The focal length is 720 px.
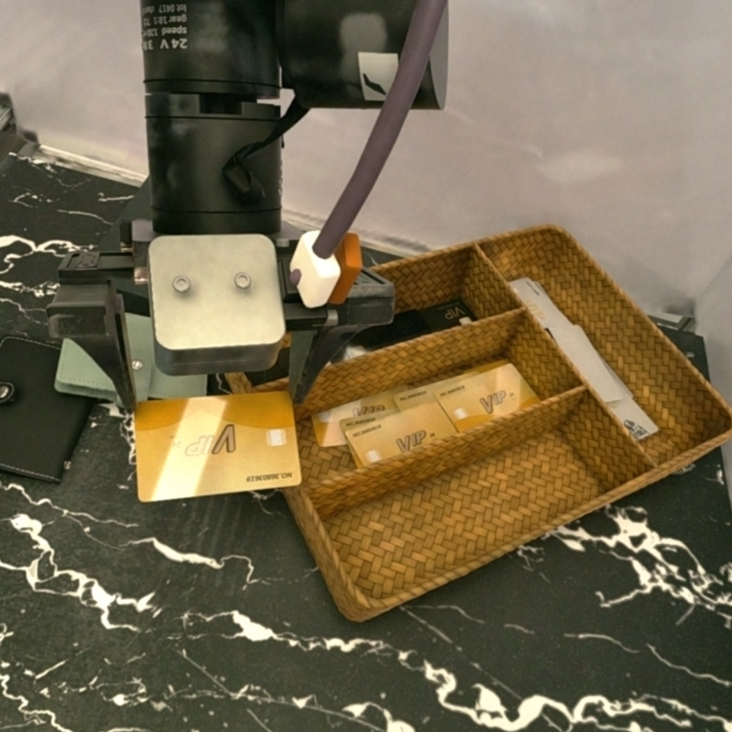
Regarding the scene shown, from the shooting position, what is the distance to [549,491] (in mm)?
558

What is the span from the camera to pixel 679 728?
1.533ft

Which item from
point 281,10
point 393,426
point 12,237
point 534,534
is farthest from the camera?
point 12,237

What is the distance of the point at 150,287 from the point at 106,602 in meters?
0.294

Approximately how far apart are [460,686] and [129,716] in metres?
0.201

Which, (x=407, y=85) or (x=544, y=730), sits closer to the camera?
(x=407, y=85)

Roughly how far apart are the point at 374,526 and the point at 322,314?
30.2 centimetres

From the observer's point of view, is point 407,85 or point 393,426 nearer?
point 407,85

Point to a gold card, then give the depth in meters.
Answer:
(181, 467), 0.378 meters

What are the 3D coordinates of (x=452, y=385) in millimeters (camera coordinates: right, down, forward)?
(72, 16, 599)

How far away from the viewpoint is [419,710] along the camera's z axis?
17.45 inches

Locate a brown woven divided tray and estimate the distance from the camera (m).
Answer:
(526,491), 0.554 m

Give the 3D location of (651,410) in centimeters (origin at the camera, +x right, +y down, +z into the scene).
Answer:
(24.9, 3.9, 62.5)

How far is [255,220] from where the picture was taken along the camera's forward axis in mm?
300

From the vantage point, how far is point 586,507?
0.483 m

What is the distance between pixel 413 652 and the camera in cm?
46.4

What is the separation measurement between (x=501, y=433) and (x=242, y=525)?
0.656 ft

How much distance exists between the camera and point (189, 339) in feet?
0.734

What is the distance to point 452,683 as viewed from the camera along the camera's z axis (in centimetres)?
45.7
